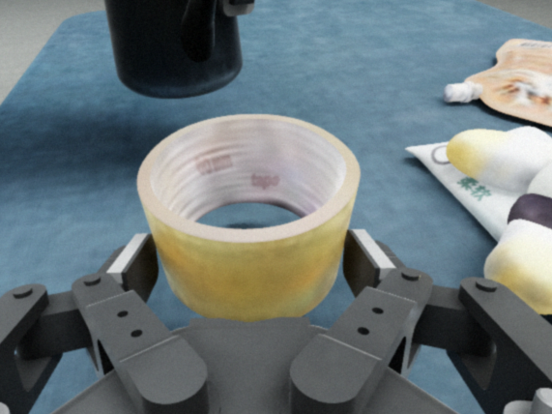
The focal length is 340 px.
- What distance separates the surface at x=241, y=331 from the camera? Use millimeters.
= 82
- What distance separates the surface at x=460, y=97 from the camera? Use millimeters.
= 350
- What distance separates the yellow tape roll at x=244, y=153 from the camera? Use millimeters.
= 183
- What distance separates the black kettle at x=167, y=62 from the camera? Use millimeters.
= 205
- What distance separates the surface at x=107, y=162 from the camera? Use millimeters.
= 273
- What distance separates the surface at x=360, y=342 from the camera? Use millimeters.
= 71
